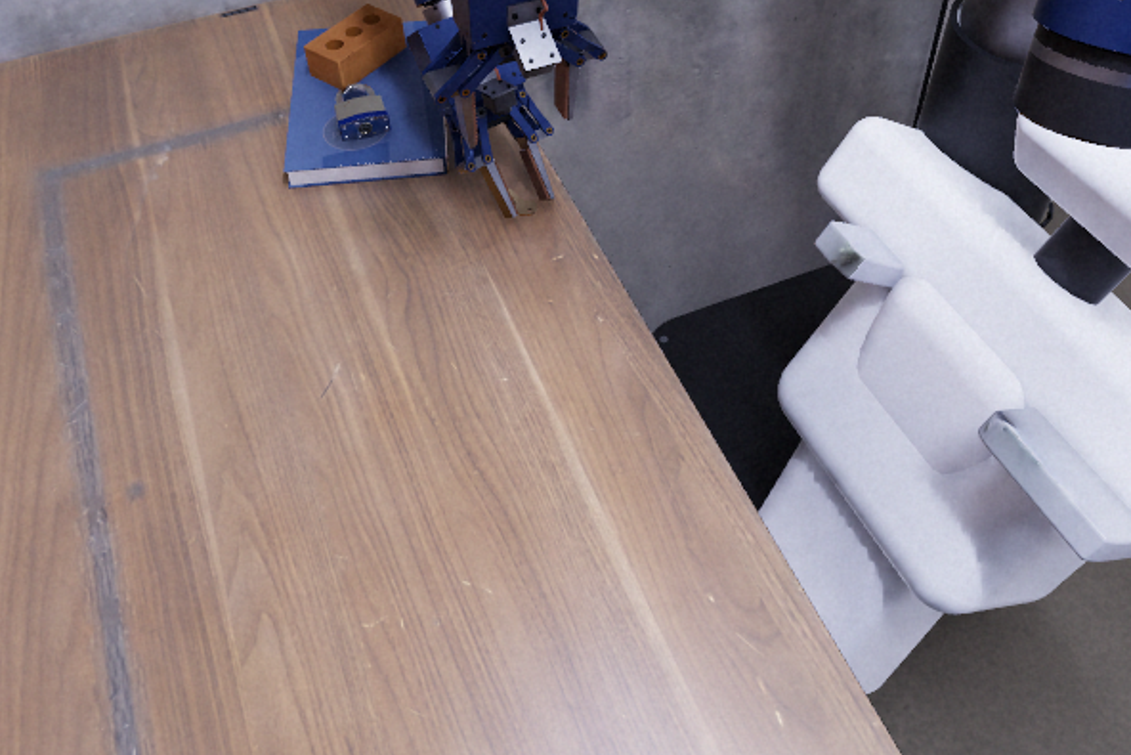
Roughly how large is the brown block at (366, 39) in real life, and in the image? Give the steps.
Actual size ≈ 11.6 cm
Opposite edges: (312, 76), (400, 17)
Apparent size = √((400 - 312)² + (76 - 17)²) = 106 px
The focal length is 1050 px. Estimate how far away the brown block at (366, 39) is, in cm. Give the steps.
Depth = focal length × actual size / apparent size = 1050 × 11.6 / 106 = 114.9 cm
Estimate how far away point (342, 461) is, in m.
0.840
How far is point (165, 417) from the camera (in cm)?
87.2
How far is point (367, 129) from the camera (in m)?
1.063
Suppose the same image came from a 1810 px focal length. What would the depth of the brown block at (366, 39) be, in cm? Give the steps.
Depth = focal length × actual size / apparent size = 1810 × 11.6 / 106 = 198.1 cm
